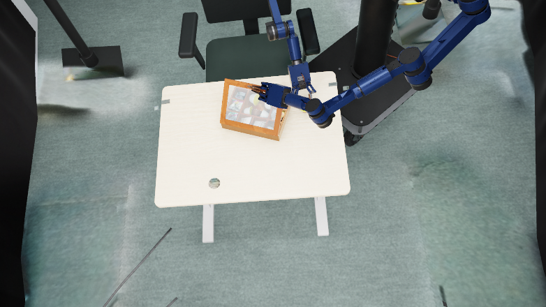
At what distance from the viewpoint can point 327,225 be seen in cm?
247.6

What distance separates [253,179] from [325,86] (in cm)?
54.3

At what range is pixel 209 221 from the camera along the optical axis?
2532 mm

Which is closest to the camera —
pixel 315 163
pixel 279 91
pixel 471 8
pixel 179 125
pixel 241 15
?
pixel 471 8

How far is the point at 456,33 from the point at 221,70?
3.829 ft

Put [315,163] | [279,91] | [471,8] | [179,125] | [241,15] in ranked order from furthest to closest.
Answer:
[241,15], [179,125], [315,163], [279,91], [471,8]

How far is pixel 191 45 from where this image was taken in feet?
7.020

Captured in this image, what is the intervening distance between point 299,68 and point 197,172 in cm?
60.9

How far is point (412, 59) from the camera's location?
1.551 metres

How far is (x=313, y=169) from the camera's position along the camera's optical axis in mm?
1910

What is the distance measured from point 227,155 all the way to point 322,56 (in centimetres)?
90.9

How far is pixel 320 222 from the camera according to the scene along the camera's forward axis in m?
2.484

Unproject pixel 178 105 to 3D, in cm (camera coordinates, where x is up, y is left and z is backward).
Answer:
(21.9, 43.2, -210.6)

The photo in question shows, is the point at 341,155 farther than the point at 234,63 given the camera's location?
No

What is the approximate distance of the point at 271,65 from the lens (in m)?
2.353

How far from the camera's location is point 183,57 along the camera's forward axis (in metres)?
2.141

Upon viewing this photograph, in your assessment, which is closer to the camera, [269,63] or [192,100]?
[192,100]

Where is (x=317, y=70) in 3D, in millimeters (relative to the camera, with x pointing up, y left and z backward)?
(442, -237, -2503)

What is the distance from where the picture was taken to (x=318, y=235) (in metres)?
2.463

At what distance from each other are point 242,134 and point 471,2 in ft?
3.257

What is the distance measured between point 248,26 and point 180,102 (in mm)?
655

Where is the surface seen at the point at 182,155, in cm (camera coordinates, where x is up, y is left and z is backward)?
(-0.7, 39.0, -198.8)

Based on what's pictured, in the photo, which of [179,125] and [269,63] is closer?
[179,125]
